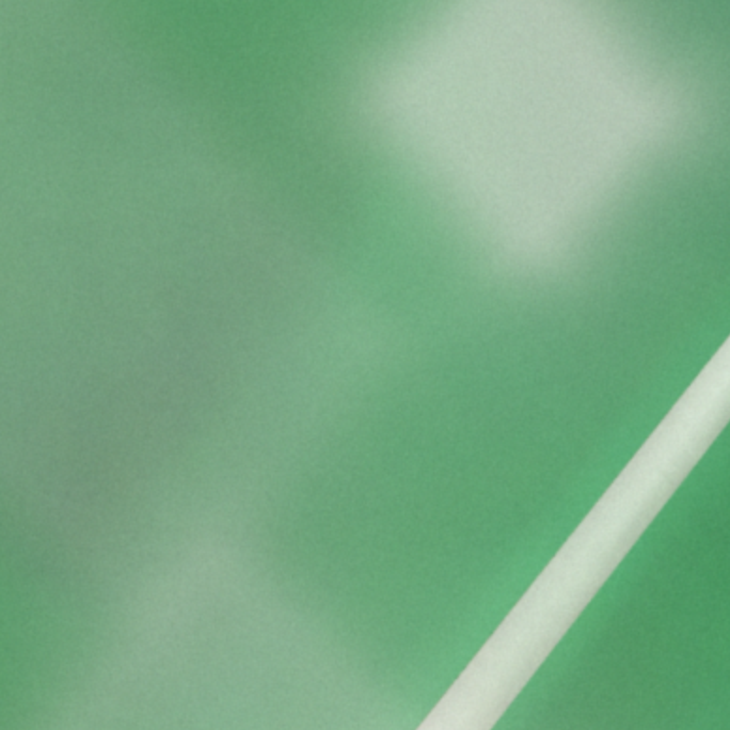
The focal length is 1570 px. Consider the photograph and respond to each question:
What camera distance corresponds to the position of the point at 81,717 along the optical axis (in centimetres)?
25.6

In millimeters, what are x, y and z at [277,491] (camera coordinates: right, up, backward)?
(-15, -22, -275)

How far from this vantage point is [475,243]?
29.6 cm

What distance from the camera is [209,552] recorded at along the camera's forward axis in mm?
268

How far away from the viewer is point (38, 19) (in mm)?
257

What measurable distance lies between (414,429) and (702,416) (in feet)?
0.219

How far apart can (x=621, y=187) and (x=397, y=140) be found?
0.051m

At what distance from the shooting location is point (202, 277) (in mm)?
269

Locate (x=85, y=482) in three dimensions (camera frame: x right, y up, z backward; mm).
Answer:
(-46, -19, -258)

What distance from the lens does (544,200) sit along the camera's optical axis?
0.304 meters

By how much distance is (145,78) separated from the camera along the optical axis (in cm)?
26.5

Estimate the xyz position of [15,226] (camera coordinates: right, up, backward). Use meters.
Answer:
(-0.057, 0.023, -0.254)

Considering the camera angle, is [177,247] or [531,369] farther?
[531,369]

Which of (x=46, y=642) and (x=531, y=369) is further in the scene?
(x=531, y=369)

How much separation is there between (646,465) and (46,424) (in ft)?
0.402

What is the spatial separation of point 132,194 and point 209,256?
1.7 cm

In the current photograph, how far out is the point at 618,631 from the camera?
0.309 meters

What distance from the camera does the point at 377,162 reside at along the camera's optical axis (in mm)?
287

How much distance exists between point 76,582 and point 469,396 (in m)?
0.082

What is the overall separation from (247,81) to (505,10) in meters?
0.057
